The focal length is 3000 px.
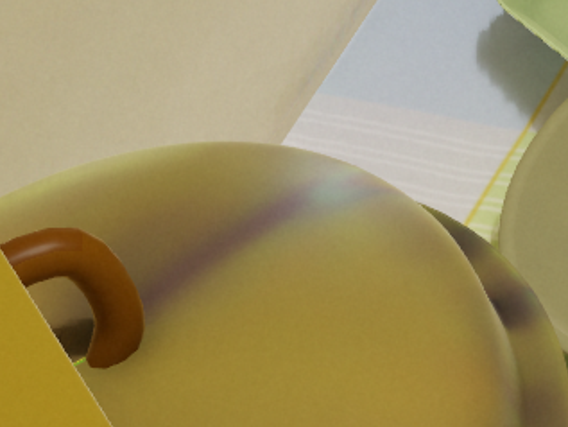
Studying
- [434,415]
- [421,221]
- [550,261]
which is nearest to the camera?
[434,415]

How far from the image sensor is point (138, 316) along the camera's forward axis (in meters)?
0.857

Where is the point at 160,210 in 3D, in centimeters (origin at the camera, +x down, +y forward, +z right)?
(-0.1, 91.0, -3.7)

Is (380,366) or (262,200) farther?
(262,200)

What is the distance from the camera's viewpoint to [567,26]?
1.292m

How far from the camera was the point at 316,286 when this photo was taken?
0.864 meters

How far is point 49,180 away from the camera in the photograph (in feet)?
3.144

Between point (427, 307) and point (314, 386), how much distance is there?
0.044 metres

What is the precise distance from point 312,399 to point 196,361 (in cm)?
3.9

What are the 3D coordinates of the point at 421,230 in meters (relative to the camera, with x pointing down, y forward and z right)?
(0.005, 0.887, 0.041)

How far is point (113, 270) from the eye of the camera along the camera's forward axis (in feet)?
2.772

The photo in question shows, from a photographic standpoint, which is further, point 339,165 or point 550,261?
point 550,261

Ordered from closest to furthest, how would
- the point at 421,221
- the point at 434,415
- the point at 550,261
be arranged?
the point at 434,415
the point at 421,221
the point at 550,261

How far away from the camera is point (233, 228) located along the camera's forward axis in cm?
89.2

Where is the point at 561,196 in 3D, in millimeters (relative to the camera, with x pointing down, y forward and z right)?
(-7, 1239, 114)

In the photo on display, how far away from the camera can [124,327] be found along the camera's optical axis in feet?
2.807

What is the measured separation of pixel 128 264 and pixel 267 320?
5.7 centimetres

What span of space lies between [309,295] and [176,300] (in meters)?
0.040

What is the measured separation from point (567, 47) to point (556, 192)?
0.239 ft

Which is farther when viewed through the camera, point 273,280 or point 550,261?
point 550,261

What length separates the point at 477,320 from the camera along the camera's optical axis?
86.1 cm

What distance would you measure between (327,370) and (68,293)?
95mm

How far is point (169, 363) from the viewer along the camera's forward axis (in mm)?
855
